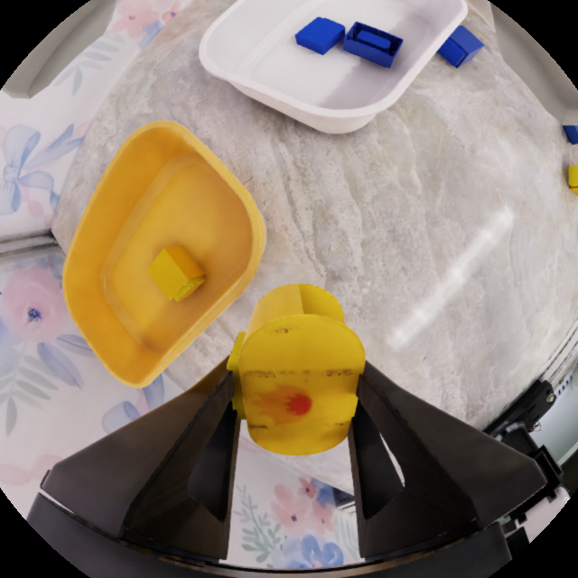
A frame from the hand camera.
The camera is separated from the blue toy brick near (370, 47) by 0.126 meters.
The distance from the camera to the spot at pixel (176, 340) minus the distance to the yellow toy brick near (301, 410) comes out to 0.174 meters.
The range from the camera to the yellow container near (134, 337) is 0.257 meters.
From the viewpoint of this photo, the spot at pixel (364, 246) is 0.200 meters away.
From the lens, the spot at pixel (321, 440) is about 0.079 meters away.
